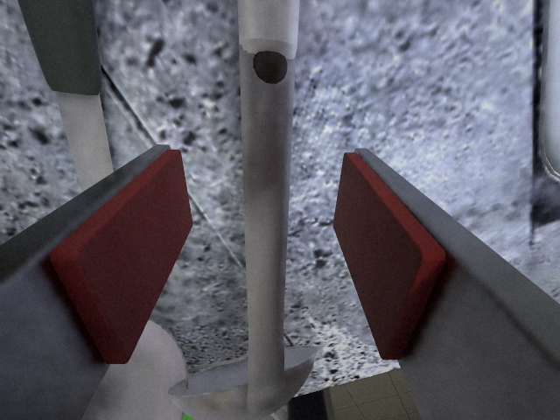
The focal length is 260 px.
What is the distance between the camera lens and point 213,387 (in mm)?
184

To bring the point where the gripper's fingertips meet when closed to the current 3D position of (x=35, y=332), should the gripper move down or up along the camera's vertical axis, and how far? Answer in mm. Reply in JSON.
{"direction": "down", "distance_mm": 19}

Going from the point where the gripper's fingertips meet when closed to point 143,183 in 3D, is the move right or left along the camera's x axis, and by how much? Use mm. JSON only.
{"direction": "left", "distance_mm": 20}

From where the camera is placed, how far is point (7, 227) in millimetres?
150

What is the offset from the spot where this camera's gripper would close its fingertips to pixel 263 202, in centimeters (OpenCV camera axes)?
(-0.1, 0.3, 2.4)

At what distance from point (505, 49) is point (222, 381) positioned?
0.827 feet

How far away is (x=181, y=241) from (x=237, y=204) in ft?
0.261

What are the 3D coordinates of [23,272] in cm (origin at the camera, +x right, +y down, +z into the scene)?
(-2.7, 0.7, 2.7)

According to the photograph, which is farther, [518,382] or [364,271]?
[364,271]

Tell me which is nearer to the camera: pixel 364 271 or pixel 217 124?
pixel 364 271

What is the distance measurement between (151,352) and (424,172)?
0.222 metres

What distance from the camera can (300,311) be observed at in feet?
0.621

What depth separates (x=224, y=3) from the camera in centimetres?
10.3

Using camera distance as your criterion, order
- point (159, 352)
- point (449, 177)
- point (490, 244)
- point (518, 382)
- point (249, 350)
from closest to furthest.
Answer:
point (518, 382) → point (249, 350) → point (449, 177) → point (490, 244) → point (159, 352)

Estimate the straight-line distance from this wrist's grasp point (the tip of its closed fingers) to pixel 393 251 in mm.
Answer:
41

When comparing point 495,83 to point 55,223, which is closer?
point 55,223

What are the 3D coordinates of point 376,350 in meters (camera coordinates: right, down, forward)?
(0.079, 0.115, 0.213)

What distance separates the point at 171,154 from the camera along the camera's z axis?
62mm

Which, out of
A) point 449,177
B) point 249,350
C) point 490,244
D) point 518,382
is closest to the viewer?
point 518,382

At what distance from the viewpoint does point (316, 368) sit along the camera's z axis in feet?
0.734

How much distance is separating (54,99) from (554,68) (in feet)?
0.738

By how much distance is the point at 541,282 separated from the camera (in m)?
0.181

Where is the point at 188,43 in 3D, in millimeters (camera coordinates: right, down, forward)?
(-38, -70, 109)

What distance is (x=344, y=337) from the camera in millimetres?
204

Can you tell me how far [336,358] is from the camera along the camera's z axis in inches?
8.55

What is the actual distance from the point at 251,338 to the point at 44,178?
0.134 meters

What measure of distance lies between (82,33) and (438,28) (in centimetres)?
14.1
